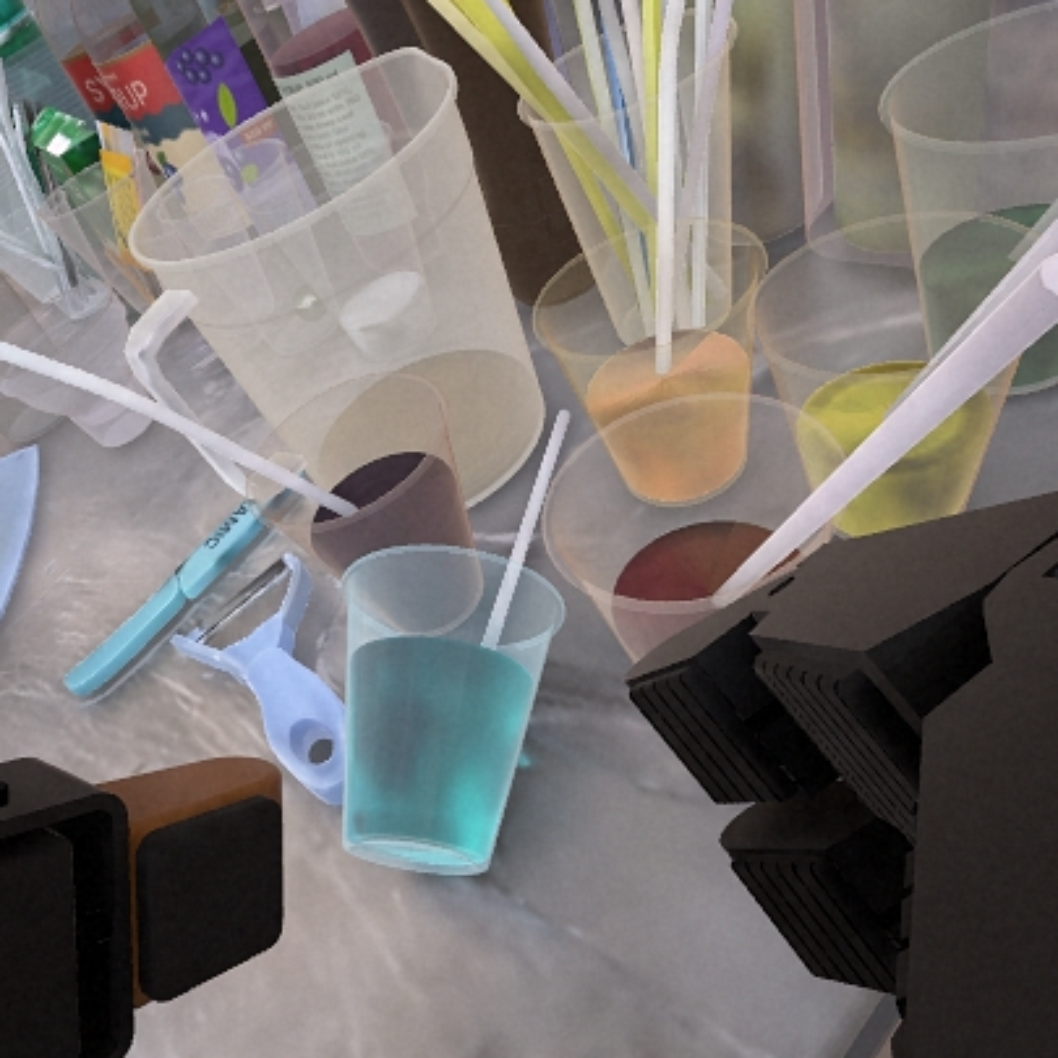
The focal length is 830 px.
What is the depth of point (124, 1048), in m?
0.104
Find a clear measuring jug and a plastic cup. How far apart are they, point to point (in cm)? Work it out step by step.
Clear measuring jug: at (333, 178), depth ≈ 36.9 cm
Plastic cup: at (421, 633), depth ≈ 24.2 cm
Offset across the image ≈ 19.8 cm
Depth offset = 36.9 − 24.2 = 12.7 cm
Distance = √(offset across the image² + depth offset²) = √(19.8² + 12.7²) = 23.5 cm
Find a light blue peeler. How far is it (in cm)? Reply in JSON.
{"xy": [306, 704], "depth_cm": 30.4}
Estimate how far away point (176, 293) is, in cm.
29.1
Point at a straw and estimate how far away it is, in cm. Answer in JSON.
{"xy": [609, 27], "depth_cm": 32.6}
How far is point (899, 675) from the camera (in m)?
0.061
